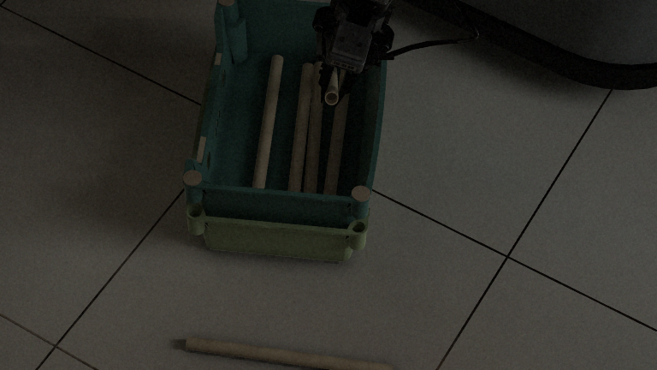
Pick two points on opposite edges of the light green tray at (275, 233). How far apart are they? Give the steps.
Actual size ≈ 21.7 cm
Opposite edges: (188, 228), (366, 235)
Apparent size = √((366 − 188)² + (235 − 228)²) = 178 px
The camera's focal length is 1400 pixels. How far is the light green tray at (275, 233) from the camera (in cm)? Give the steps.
Distance = focal length × actual size / apparent size = 1400 × 21.7 / 178 = 170.7 cm
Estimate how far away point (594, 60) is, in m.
1.845
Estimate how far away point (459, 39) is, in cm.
149.6
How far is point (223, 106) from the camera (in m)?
1.816
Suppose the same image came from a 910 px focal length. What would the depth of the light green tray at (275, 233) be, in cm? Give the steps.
Distance = focal length × actual size / apparent size = 910 × 21.7 / 178 = 110.9 cm
